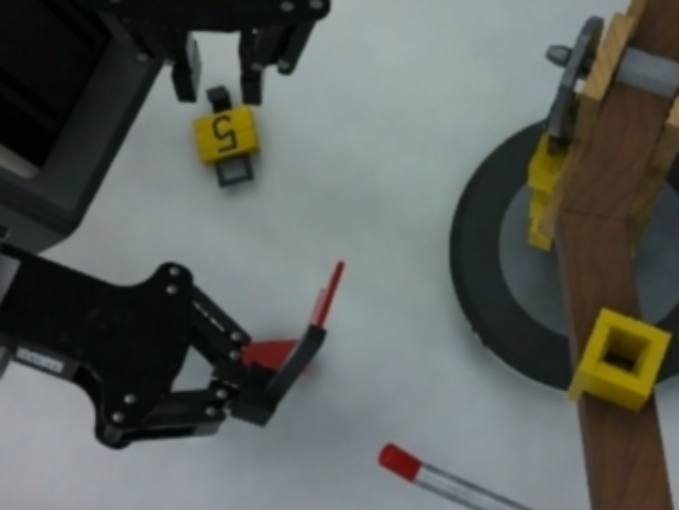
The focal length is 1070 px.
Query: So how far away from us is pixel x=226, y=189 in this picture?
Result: 26.2 inches
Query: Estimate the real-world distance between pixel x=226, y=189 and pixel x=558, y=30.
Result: 8.8 inches
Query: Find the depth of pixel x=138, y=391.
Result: 18.7 inches
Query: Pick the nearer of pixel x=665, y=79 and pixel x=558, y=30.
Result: pixel x=665, y=79
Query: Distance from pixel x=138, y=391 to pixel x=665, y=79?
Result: 10.2 inches
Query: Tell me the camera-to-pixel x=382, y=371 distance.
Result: 24.7 inches
